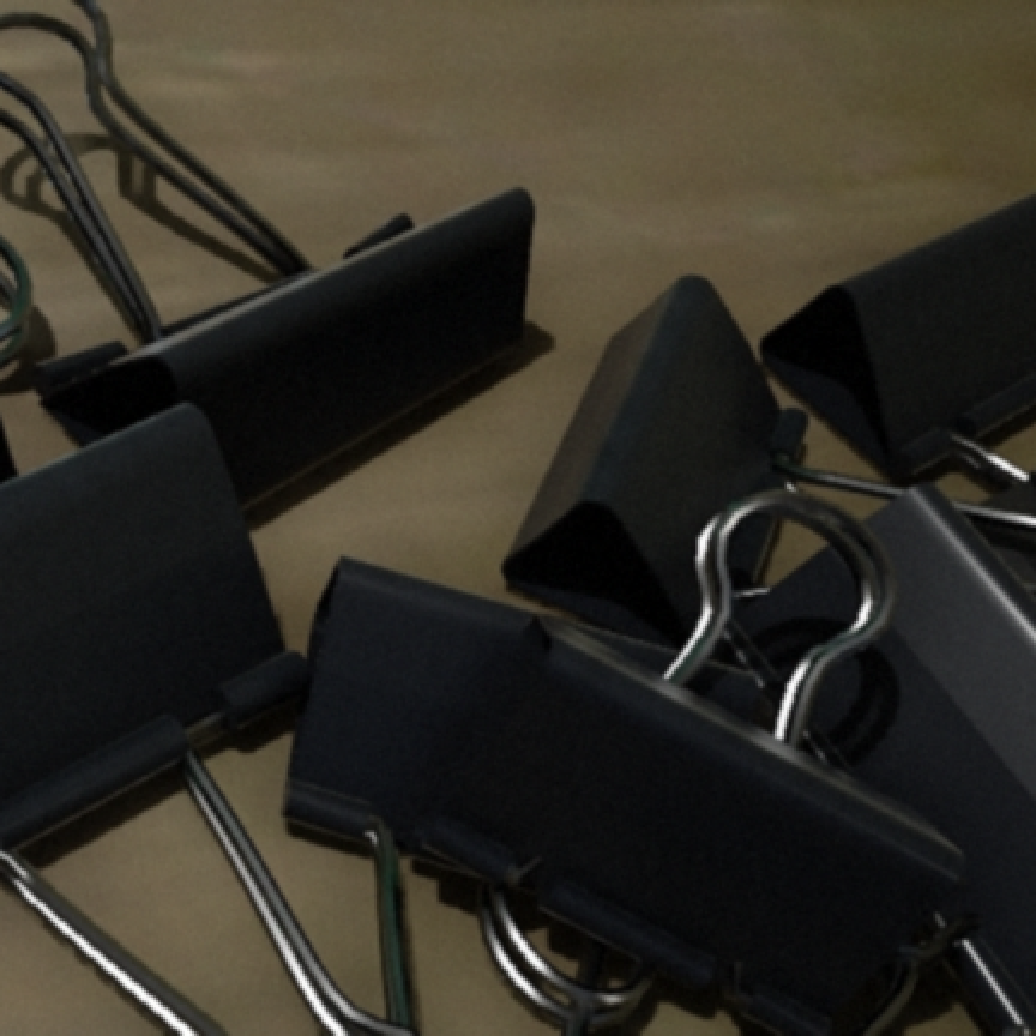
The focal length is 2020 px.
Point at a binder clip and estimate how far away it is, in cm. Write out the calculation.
Location: (893, 382)
Edge pixels: (898, 254), (987, 484)
Size in pixels = √((987 − 898)² + (484 − 254)²) = 247 px
True size ≈ 2.3 cm
Depth = focal length × true size ÷ size in pixels = 2020 × 2.3 ÷ 247 = 18.8 cm
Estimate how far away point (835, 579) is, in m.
0.164
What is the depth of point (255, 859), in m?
0.143
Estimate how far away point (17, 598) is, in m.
0.142
